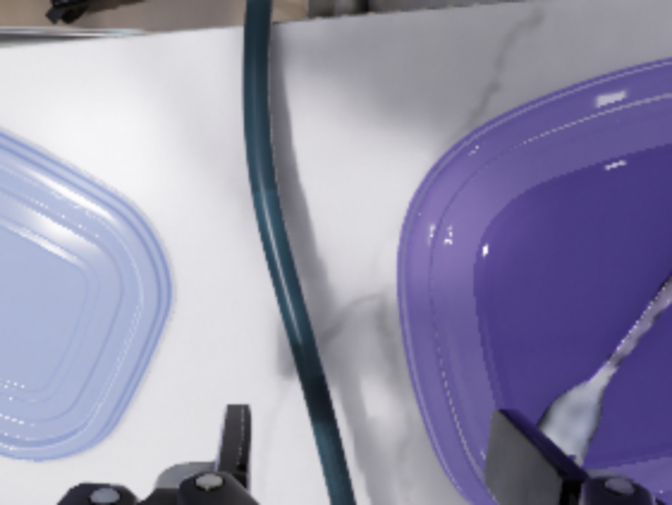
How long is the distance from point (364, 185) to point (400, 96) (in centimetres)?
3.1

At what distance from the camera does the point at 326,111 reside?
8.66 inches

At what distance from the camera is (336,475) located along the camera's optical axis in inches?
7.86

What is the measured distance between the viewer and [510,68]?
0.736ft

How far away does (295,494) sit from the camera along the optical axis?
0.246m

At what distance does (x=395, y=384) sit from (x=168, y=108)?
0.427 feet

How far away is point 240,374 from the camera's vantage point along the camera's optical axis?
0.768ft

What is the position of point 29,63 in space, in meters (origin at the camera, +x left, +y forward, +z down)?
(0.104, 0.206, -0.063)

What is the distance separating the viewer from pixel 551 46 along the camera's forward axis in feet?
0.737

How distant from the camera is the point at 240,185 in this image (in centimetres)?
22.1

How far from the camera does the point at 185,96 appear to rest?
21.4cm

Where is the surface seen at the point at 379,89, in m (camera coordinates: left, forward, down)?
(-0.012, 0.221, -0.054)

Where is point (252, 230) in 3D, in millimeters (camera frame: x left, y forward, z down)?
(32, 225, -7)

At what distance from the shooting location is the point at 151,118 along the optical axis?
0.214 meters
